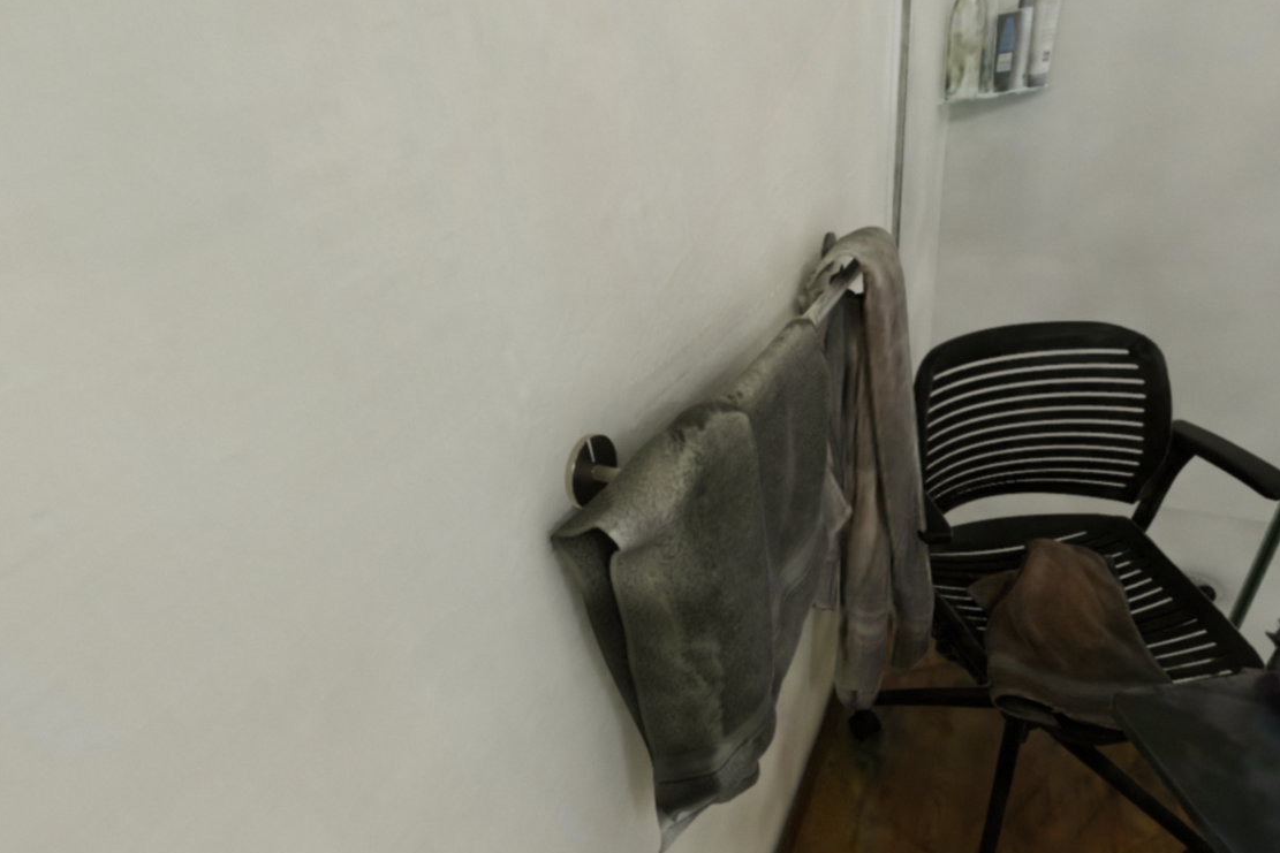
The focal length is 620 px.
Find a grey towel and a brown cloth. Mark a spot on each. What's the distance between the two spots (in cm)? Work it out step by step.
Grey towel: pixel (690, 550), depth ~ 40.5 cm
Brown cloth: pixel (1061, 606), depth ~ 103.8 cm
Offset across the image ~ 67.5 cm
Depth offset = 103.8 - 40.5 = 63.3 cm
Distance = sqrt(offset across the image**2 + depth offset**2) = sqrt(67.5**2 + 63.3**2) = 92.5 cm
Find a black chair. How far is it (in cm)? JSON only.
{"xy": [951, 630], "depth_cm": 104.4}
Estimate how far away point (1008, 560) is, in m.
1.23
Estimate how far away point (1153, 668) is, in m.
0.94
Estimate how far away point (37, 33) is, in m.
0.18
